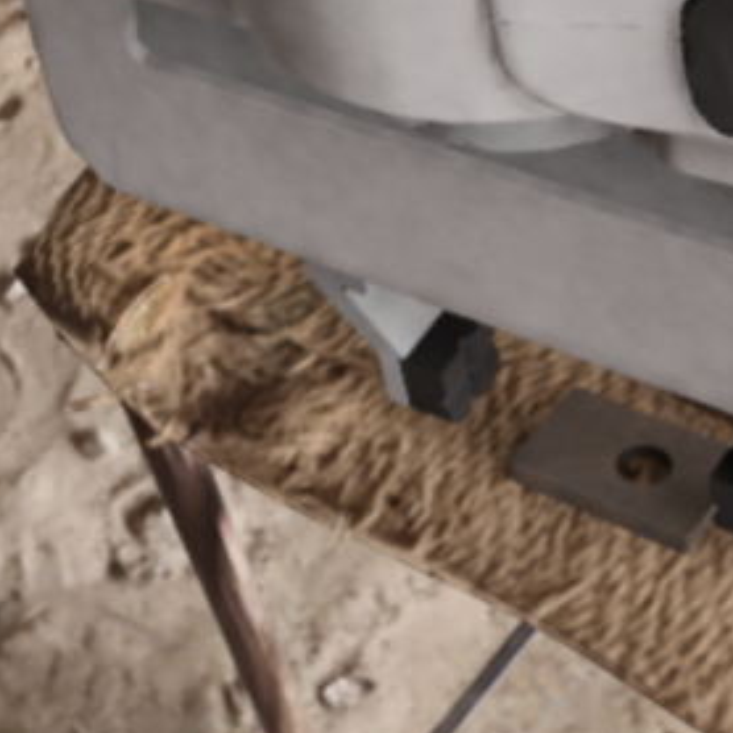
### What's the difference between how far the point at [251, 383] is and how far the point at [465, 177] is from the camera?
Around 10.8 centimeters.

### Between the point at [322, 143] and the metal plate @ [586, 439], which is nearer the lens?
The point at [322, 143].

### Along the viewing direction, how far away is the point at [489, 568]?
Around 39.4 centimeters.

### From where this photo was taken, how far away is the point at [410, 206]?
Around 33.9 centimeters.

